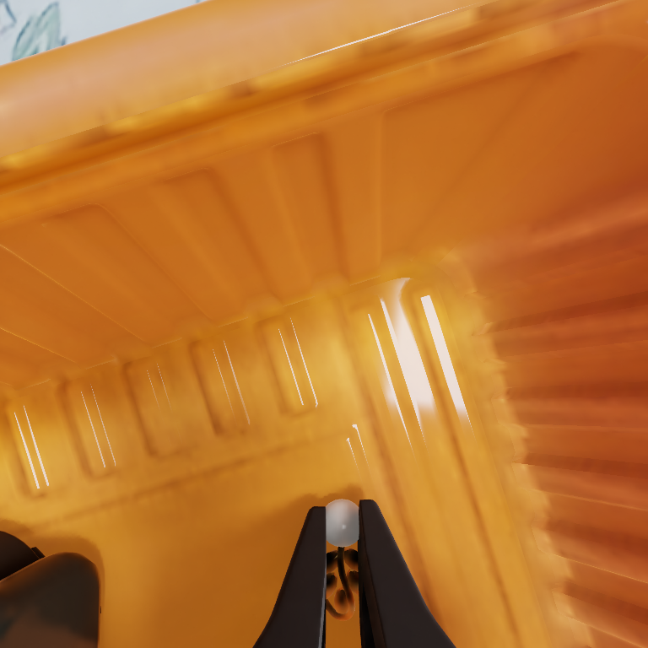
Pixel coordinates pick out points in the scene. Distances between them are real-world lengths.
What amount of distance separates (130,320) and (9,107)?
5.2cm

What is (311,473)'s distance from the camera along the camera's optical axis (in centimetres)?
12.8

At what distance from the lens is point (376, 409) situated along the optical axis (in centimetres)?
12.8

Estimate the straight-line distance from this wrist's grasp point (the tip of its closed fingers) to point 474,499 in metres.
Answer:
0.030

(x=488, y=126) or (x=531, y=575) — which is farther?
(x=531, y=575)

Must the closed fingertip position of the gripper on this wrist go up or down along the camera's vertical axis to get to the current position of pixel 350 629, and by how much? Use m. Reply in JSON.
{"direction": "down", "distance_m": 0.025}

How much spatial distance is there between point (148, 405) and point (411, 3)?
0.095 metres

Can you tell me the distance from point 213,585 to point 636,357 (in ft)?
0.318

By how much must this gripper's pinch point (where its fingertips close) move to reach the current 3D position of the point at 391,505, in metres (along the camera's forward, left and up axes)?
(0.005, -0.011, 0.002)

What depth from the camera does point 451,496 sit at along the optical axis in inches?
5.06

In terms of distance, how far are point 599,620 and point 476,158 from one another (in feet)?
0.305

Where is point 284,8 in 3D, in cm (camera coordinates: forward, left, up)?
(6.6, 0.4, 3.6)

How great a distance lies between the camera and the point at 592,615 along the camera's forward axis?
0.117m

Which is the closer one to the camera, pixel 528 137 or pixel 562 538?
pixel 528 137

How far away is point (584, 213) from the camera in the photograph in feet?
0.306

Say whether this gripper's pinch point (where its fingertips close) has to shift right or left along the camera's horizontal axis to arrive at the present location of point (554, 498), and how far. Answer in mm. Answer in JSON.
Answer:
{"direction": "right", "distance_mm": 44}

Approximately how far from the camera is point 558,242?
3.90 inches

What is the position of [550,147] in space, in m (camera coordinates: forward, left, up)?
(0.091, -0.035, 0.028)

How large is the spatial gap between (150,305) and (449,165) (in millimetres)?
60

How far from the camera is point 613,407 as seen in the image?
9.8 cm

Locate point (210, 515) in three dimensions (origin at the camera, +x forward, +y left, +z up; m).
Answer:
(0.128, 0.025, -0.042)

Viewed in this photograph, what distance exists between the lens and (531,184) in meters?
0.098

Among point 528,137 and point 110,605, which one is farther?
point 110,605

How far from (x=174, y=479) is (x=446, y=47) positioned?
10.1cm

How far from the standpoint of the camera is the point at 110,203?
0.076 metres
